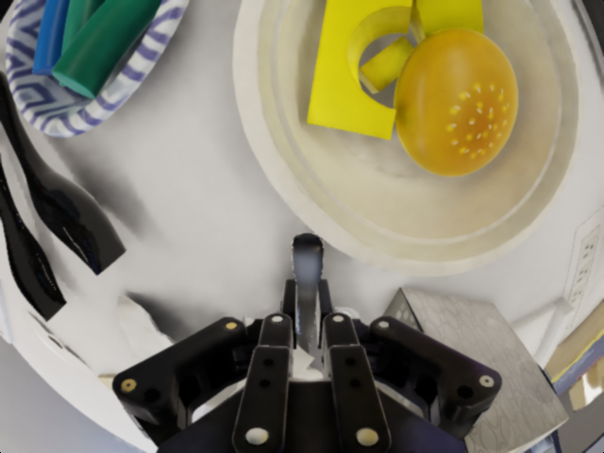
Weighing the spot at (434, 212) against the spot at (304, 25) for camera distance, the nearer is the spot at (304, 25).
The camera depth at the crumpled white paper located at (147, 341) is 18.2 centimetres.
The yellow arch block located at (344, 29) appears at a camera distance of 7.0 centimetres.
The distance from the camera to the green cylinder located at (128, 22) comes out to 7.3 centimetres.
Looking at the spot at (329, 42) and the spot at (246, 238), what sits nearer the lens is the spot at (329, 42).
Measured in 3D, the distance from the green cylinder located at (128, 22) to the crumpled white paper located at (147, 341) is 22.7 centimetres.
